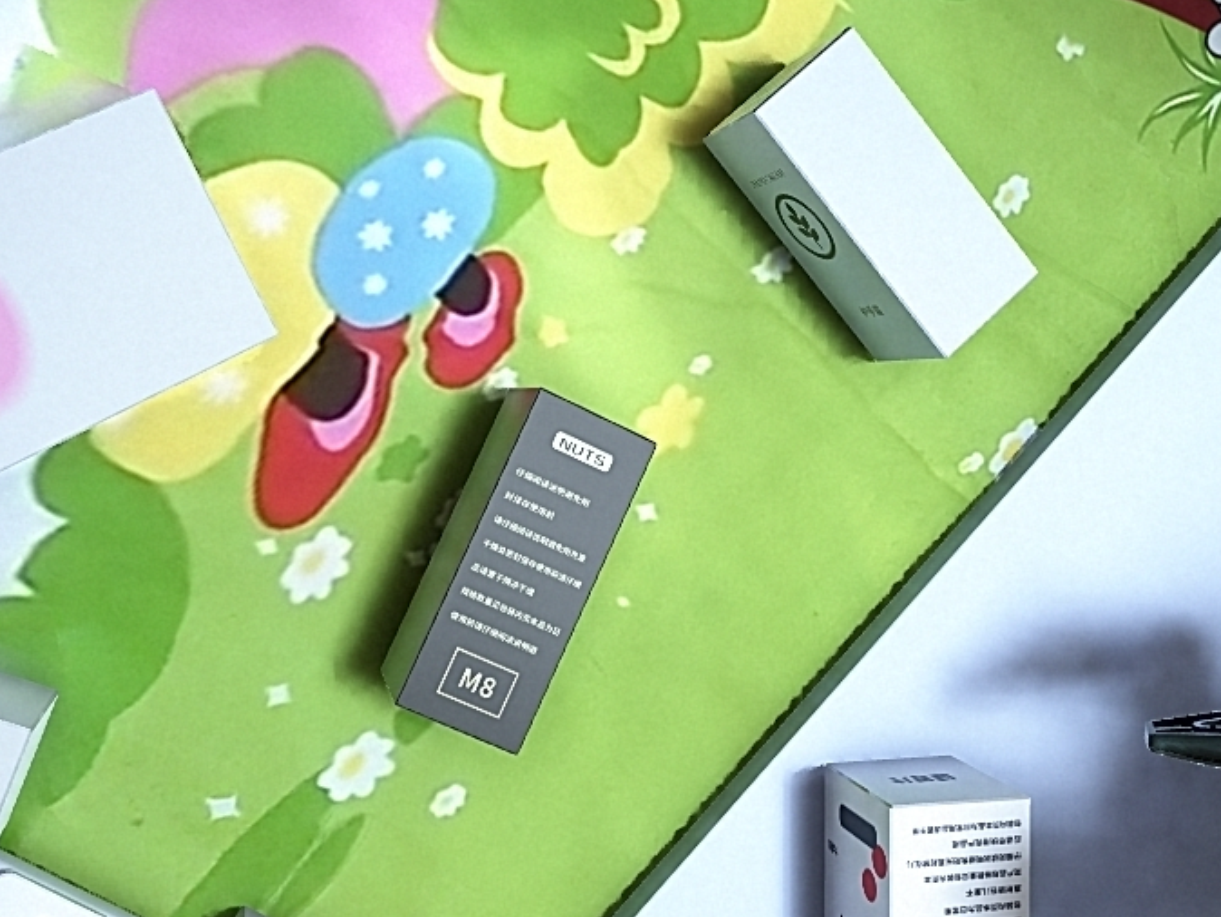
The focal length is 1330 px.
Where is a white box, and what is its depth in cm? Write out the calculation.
Pixel: (913, 203)
Endpoints: (772, 77), (974, 333)
Size in pixels = √((974 − 772)² + (333 − 77)²) = 326 px
True size ≈ 8.4 cm
Distance from the camera = focal length × true size ÷ size in pixels = 1330 × 8.4 ÷ 326 = 34.3 cm
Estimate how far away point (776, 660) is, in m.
0.378
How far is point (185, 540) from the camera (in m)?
0.343
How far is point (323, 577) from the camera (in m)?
0.351
